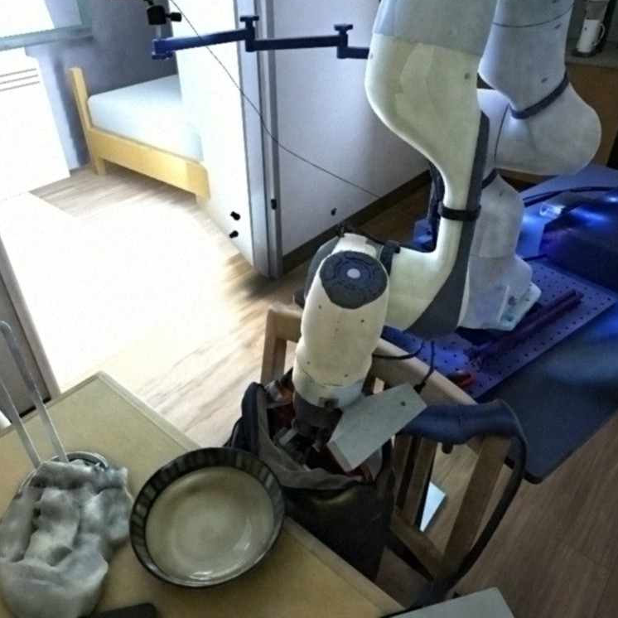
breadth of the shallow bowl ... 0.198 meters
